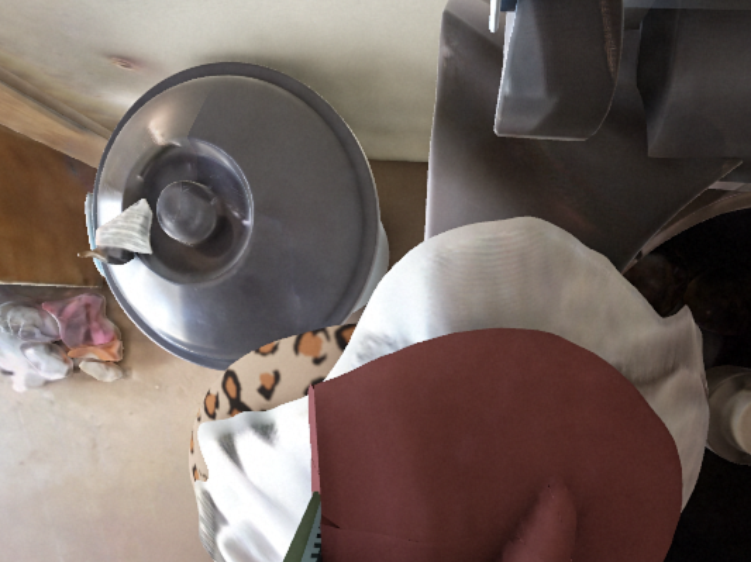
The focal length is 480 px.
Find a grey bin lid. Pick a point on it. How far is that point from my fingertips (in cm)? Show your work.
Where the fingertips would meet: pixel (418, 523), depth ≈ 16.0 cm
Grey bin lid: pixel (199, 223), depth ≈ 61.8 cm
Ahead = object depth - fingertip depth = 61.8 - 16.0 = 45.8 cm
Right of the fingertips ≈ -28.2 cm
Down from the fingertips ≈ -22.0 cm
Distance = sqrt(ahead^2 + right^2 + down^2) = sqrt(45.8^2 + (-28.2)^2 + (-22.0)^2) = 58.1 cm
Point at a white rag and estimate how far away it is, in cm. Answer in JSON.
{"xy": [38, 352], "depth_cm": 129.9}
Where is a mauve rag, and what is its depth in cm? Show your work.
Location: (90, 317)
Opposite edges: (76, 297), (86, 346)
Size in pixels = sqrt((86 - 76)^2 + (346 - 297)^2) = 50 px
Real size ≈ 13.4 cm
Depth = focal length * real size / size in pixels = 480 * 13.4 / 50 = 128.6 cm
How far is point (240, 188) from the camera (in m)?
0.640
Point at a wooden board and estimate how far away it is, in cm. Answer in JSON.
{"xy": [34, 117], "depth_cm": 87.5}
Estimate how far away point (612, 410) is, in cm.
13.4
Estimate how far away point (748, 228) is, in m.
0.735
